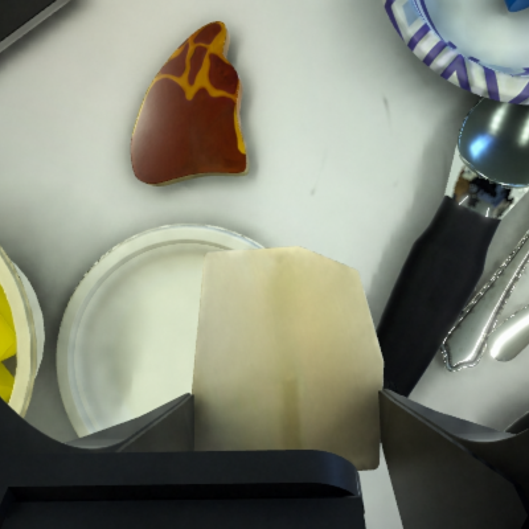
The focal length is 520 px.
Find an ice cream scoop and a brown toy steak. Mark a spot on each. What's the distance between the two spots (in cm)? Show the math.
Ice cream scoop: pixel (421, 292), depth: about 25.0 cm
Brown toy steak: pixel (187, 89), depth: about 27.9 cm
Difference across the image: about 16.0 cm
Depth difference = 27.9 - 25.0 = 2.9 cm
Total distance = sqrt(difference across the image^2 + depth difference^2) = sqrt(16.0^2 + 2.9^2) = 16.3 cm
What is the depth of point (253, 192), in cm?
28.7
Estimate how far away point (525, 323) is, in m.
0.264
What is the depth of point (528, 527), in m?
0.071
